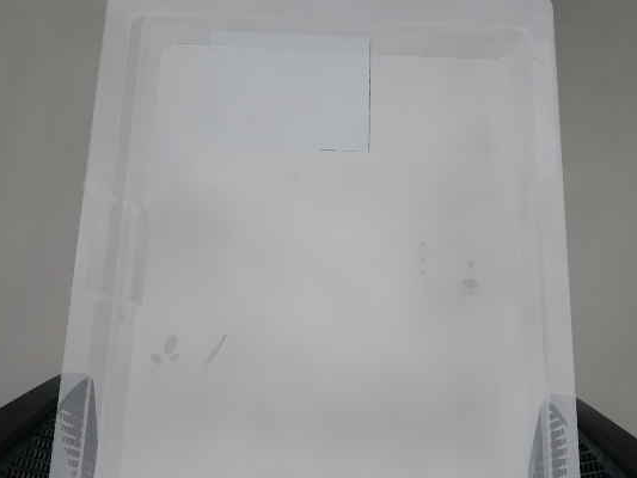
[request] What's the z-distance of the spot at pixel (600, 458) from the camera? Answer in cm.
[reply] It's roughly 9.3 cm from the lens.
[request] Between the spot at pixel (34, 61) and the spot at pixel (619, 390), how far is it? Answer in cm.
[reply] Close to 23.5 cm.
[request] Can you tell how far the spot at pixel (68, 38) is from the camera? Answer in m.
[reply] It's roughly 0.218 m from the lens.
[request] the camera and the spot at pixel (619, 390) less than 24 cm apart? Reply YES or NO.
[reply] YES
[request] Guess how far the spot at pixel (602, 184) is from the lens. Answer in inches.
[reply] It's about 8.2 in away.
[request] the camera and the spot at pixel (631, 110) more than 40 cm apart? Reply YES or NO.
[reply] NO
